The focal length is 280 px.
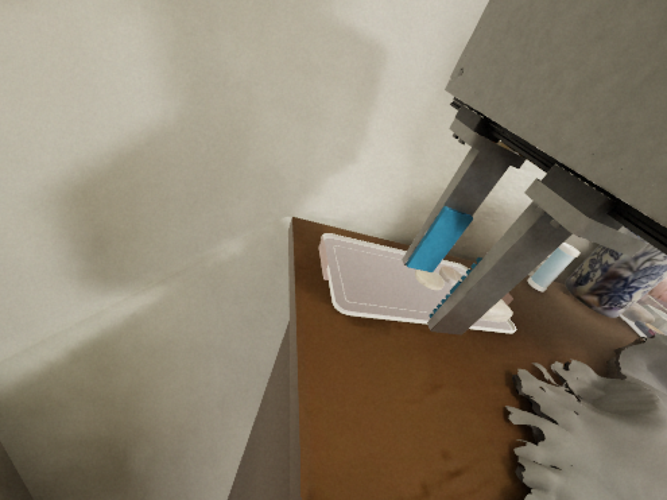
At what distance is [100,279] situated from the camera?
0.281 metres

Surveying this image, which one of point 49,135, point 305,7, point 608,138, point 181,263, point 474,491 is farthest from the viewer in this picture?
point 181,263

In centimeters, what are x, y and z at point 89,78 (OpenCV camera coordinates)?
(-14.5, -10.3, 20.3)

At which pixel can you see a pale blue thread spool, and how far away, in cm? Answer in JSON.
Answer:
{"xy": [555, 266], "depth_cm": 29.1}

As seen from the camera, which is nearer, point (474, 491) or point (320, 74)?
point (474, 491)

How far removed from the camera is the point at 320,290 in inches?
7.39

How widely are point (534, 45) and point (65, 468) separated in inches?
27.27

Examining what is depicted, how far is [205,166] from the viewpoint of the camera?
0.236m

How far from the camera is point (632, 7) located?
7.1cm

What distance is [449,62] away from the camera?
0.211m

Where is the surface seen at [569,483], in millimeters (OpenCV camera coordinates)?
(111, 109, 109)

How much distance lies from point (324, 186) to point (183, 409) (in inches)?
14.61

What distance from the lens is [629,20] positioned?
71mm

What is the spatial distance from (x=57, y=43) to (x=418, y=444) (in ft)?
0.957

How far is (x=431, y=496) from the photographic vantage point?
101 mm

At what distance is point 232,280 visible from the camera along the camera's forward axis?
0.298 metres

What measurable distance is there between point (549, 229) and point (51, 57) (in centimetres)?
28.2

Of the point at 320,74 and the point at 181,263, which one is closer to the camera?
the point at 320,74
